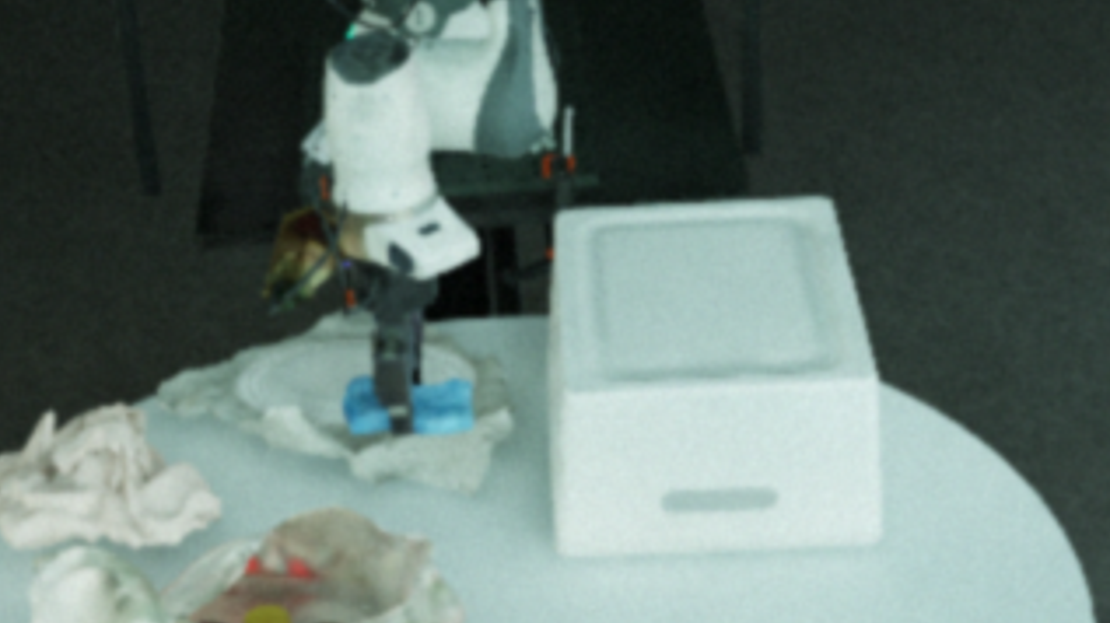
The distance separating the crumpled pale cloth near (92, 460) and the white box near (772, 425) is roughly 0.61 metres.
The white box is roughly 0.28 metres across.
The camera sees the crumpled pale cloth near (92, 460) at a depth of 2.45 metres.
